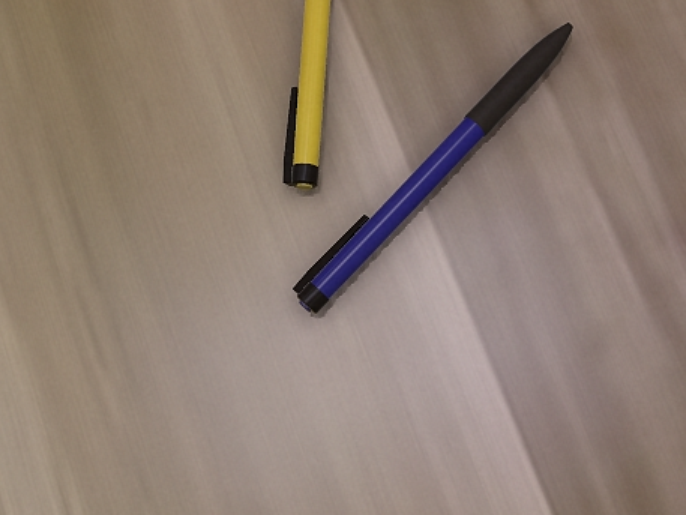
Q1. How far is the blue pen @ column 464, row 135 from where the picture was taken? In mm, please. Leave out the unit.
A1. 373

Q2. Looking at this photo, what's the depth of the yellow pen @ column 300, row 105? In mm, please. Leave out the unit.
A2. 383

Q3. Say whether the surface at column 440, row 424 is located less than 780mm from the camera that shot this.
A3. yes

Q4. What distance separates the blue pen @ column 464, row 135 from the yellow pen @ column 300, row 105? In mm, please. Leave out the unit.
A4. 62

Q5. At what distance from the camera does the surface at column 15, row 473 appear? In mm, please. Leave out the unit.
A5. 372

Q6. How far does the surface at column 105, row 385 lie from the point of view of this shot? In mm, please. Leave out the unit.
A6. 376

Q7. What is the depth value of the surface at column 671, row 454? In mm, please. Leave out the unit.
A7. 350

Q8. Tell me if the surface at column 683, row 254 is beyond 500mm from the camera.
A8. no

